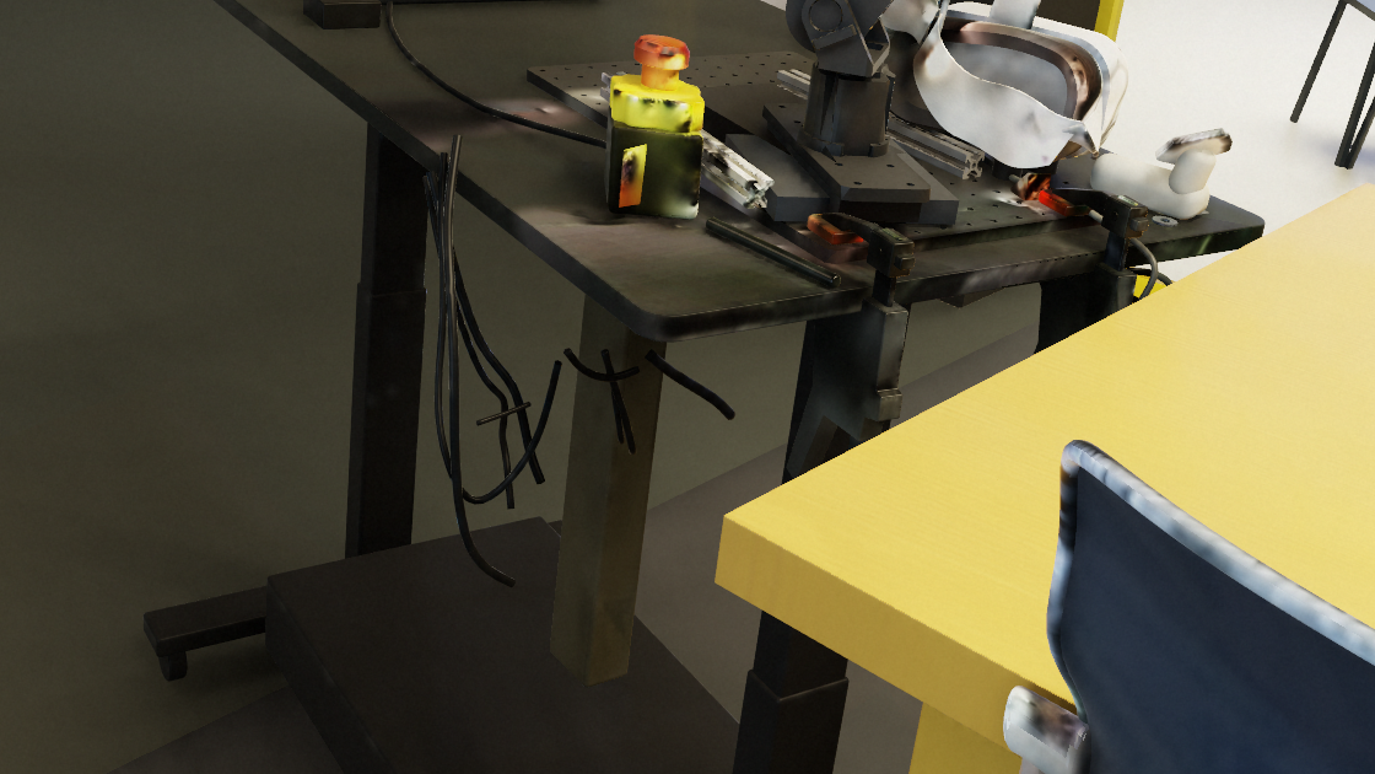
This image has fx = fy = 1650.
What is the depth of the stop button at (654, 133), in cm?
119.2
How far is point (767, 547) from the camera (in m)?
0.81
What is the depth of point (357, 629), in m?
2.02
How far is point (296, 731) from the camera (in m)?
2.13
